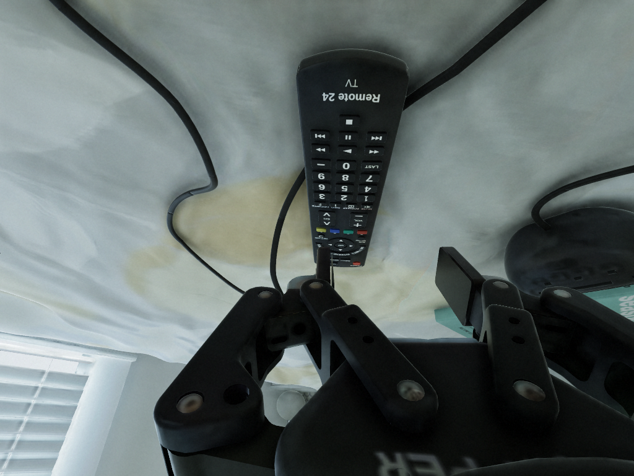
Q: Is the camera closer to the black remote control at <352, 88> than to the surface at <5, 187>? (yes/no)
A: Yes
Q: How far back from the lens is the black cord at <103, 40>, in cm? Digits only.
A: 14.0
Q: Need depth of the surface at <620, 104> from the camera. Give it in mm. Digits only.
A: 155
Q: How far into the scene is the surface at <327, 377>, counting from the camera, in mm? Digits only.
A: 104
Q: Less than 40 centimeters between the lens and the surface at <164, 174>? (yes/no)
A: Yes
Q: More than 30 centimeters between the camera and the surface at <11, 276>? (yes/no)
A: Yes
